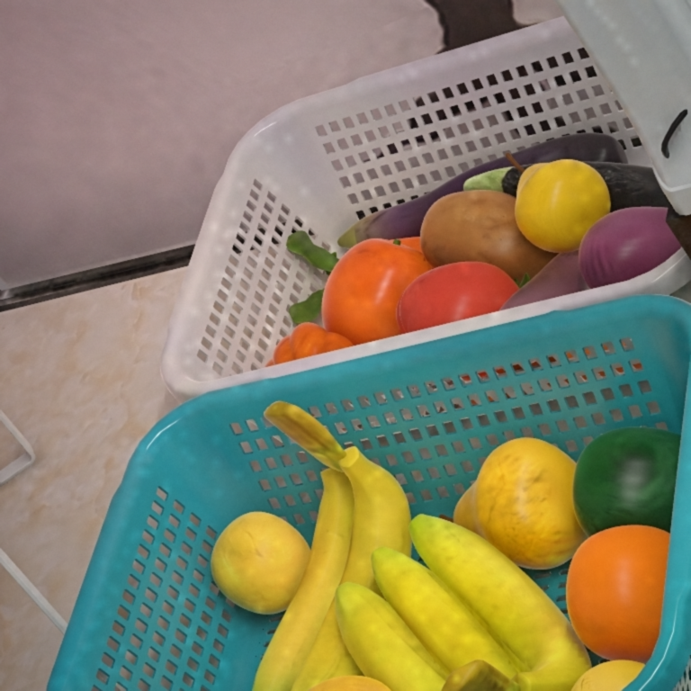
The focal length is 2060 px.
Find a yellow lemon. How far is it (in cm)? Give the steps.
Pixel: (252, 563)
Endpoints: (237, 604), (280, 518)
Size in pixels = √((280 − 237)² + (604 − 518)²) = 96 px
Physical size ≈ 5.4 cm
Depth = focal length × physical size / size in pixels = 2060 × 5.4 / 96 = 115.9 cm
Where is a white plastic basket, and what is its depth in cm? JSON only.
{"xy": [290, 171], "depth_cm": 137.1}
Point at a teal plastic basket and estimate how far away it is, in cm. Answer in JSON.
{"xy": [194, 458], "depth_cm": 119.0}
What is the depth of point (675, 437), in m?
1.06
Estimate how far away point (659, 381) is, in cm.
107.4
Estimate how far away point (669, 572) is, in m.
0.92
